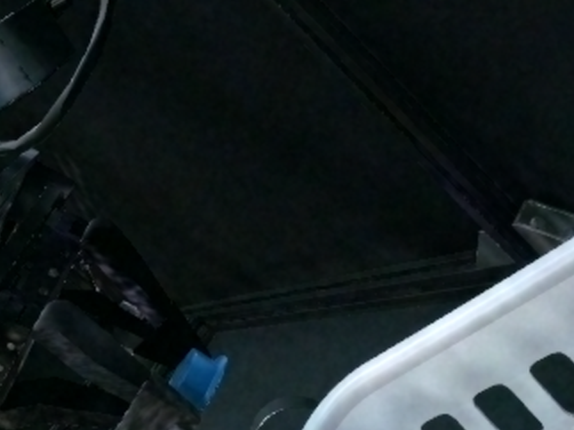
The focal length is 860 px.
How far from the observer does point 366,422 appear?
34.7cm

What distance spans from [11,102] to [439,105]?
0.257 metres

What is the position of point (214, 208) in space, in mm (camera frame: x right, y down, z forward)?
(-60, -5, 697)

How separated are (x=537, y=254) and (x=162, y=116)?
28.3 cm

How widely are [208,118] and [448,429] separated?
0.260 meters

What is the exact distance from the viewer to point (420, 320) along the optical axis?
0.579 metres

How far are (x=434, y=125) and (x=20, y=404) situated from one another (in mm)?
265

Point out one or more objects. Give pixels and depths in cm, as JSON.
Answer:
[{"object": "metallic cookie cutter", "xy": [271, 406], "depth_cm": 47.4}]

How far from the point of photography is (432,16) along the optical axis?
0.424m

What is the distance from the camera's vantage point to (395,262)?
2.050 feet

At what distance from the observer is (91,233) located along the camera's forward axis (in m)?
0.366

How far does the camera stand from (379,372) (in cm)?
34.0

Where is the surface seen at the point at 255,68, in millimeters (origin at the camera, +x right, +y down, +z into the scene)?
(-20, -90, 527)

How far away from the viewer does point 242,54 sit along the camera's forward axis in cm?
52.2

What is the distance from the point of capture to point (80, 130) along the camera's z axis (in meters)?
0.716
